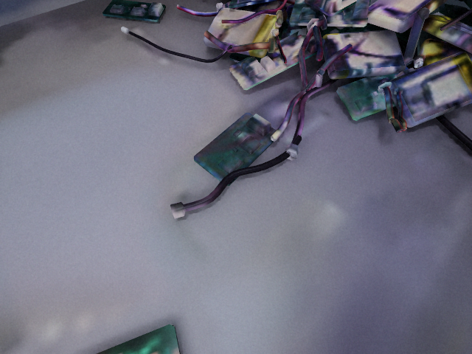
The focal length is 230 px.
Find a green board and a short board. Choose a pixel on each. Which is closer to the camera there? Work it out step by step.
Green board: pixel (241, 147), depth ≈ 8.7 cm
Short board: pixel (136, 7), depth ≈ 13.5 cm
Depths: 8.7 < 13.5
Answer: green board
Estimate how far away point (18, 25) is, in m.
0.124
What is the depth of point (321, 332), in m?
0.061
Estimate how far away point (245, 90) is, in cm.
10.7
